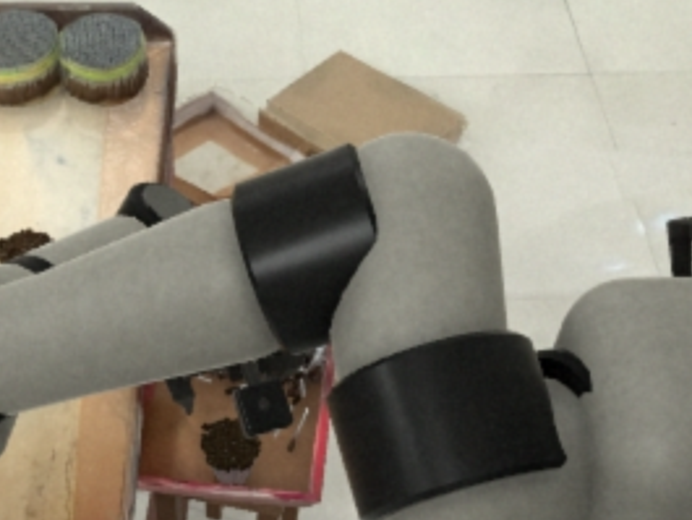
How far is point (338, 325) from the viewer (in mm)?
503

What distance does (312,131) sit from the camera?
2.210 m

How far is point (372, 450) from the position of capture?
46.9 centimetres

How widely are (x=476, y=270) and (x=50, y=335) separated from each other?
203 mm

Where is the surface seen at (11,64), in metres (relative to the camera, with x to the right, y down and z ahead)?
(-0.362, -0.213, 1.193)

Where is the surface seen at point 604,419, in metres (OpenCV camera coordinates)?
(0.107, 0.067, 0.475)

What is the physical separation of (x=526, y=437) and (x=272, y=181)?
0.530ft

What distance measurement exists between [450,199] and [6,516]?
561 mm

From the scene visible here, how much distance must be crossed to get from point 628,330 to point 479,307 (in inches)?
2.49

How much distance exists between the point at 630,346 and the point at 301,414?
0.722 metres

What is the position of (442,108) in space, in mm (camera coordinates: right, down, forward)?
(186, -296, 2270)

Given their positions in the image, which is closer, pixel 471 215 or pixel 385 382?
pixel 385 382

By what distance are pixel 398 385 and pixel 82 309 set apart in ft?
0.523

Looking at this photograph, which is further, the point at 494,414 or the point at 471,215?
the point at 471,215

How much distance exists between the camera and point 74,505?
35.45 inches

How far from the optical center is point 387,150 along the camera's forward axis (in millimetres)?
510

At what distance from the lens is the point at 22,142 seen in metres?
1.192

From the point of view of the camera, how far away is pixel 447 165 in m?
0.506

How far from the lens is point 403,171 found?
0.500m

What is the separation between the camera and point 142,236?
0.531m
